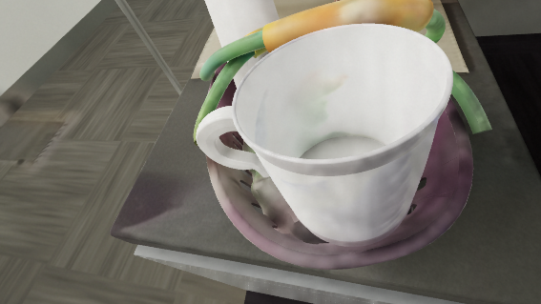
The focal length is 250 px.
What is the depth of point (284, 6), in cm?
44.0
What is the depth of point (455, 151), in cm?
14.0
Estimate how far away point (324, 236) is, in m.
0.121
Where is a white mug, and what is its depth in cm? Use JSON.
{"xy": [340, 82], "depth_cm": 12.8}
